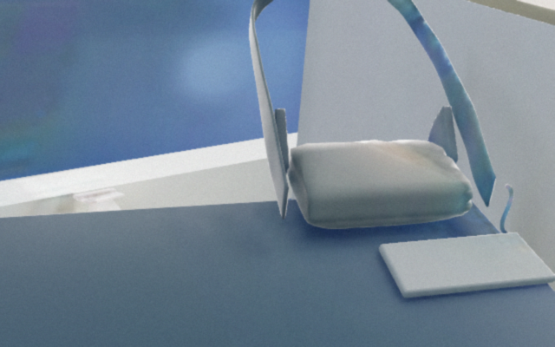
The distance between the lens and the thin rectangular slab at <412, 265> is 55.1 cm.
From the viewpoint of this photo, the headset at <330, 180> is 59.2 cm away.
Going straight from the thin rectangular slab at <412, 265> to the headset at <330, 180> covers 11.0 cm.
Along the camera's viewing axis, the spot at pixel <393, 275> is 54.2 cm out.
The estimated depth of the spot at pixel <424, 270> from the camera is 54.5 cm.
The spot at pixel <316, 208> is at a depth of 57.7 cm.
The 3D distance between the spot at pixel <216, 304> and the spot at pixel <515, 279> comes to 26.4 cm.
